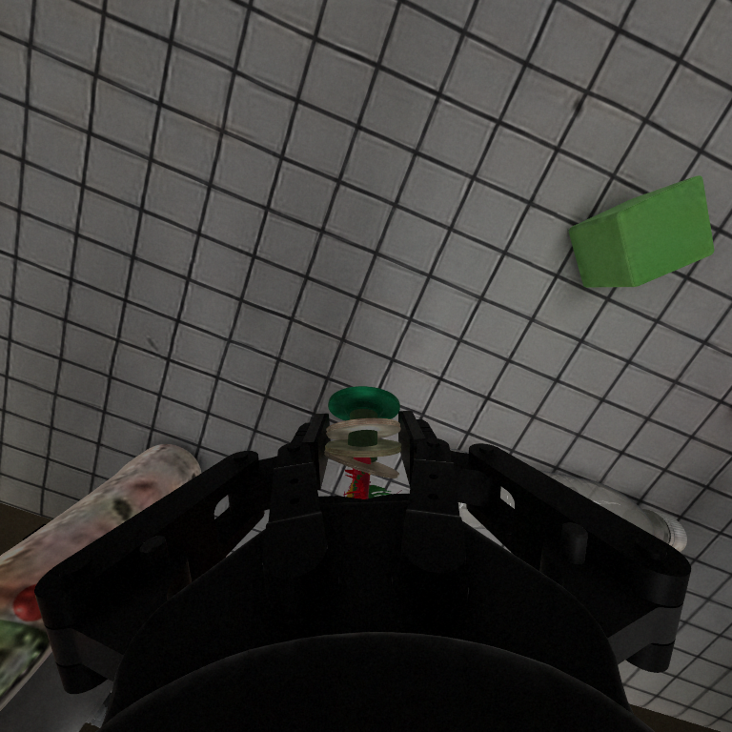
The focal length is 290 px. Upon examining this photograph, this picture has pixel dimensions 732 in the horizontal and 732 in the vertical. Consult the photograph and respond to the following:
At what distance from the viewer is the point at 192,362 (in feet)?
0.859

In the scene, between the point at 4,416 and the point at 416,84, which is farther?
the point at 4,416

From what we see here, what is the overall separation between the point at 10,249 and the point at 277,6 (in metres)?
0.285

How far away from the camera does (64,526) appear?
18.6 centimetres

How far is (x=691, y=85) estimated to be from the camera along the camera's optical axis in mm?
198

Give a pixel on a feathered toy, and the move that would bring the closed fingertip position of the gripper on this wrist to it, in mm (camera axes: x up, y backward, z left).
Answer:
[360,433], offset (3, 12, 2)

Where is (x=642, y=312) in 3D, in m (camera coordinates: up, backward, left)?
(0.045, -0.238, -0.231)

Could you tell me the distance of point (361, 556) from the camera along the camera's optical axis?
0.063 meters

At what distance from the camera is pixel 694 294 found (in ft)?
0.765

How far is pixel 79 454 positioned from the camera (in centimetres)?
29.1

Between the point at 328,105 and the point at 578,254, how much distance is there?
0.219 metres

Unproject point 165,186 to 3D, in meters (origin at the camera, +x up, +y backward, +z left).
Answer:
(0.141, -0.225, 0.158)

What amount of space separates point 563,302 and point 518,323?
0.039 metres

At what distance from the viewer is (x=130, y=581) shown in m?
0.064

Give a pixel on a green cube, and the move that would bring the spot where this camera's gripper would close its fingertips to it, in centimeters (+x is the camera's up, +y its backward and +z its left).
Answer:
[625,242], offset (11.4, -3.0, -16.5)

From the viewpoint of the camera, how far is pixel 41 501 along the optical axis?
0.308m

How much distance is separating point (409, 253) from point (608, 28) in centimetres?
19.0

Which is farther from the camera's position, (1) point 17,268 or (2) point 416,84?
(1) point 17,268

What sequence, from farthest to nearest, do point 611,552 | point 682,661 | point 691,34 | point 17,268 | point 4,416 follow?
point 682,661, point 4,416, point 17,268, point 691,34, point 611,552
